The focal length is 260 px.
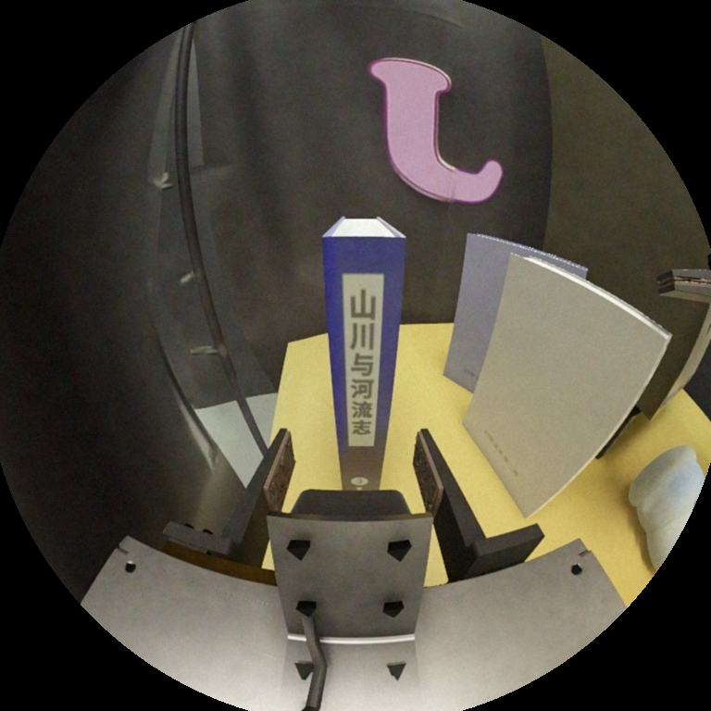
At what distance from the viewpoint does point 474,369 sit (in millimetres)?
385

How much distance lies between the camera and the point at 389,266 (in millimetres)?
106

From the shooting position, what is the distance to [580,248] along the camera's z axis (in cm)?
26.3

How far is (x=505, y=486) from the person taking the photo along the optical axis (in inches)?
9.94

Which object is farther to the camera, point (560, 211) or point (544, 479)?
point (560, 211)

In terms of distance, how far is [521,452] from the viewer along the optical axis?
0.749ft

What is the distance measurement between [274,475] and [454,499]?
0.247 feet

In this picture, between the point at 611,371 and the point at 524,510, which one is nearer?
the point at 611,371

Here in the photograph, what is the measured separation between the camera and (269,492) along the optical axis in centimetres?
9.2

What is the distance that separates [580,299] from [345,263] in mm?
186

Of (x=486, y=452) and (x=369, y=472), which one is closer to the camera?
(x=369, y=472)

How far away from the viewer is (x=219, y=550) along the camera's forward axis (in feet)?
0.175

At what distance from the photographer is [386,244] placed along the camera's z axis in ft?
0.331

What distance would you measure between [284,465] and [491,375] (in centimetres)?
25.4

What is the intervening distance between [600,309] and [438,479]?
0.572 feet

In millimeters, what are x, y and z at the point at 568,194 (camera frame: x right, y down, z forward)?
(345, -259, 251)

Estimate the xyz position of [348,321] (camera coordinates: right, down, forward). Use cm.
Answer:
(-0.3, -1.6, 12.2)
